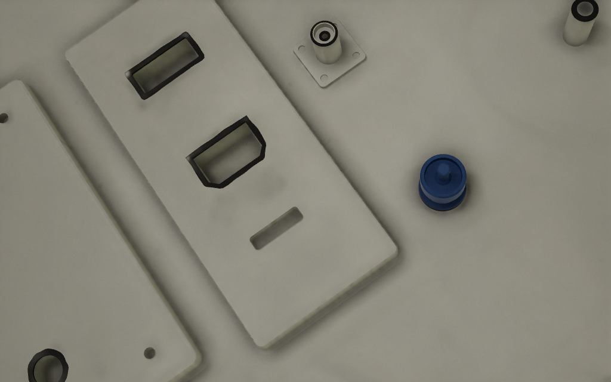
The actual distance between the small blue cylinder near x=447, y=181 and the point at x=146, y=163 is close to 92mm.
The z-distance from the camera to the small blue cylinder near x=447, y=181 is 261mm.
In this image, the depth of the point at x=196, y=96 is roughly 283mm.
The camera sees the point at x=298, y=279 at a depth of 265mm.
